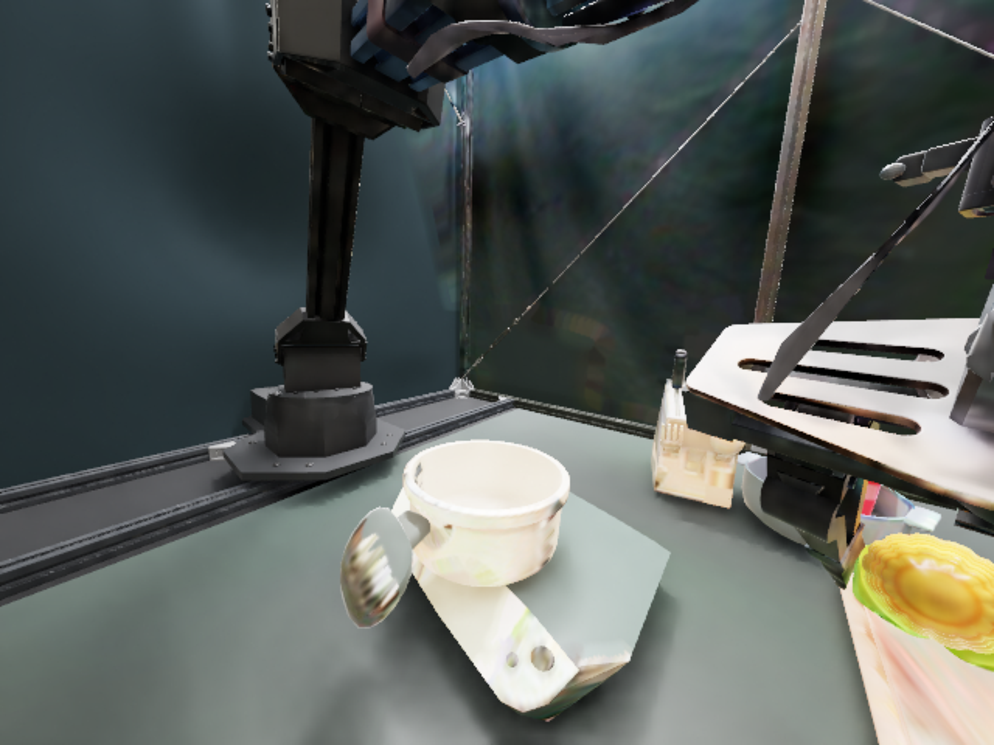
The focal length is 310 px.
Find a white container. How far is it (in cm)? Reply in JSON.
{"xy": [468, 488], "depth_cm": 29.9}
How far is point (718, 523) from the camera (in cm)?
32.8
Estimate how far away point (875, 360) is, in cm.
9.4
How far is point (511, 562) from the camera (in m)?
0.193
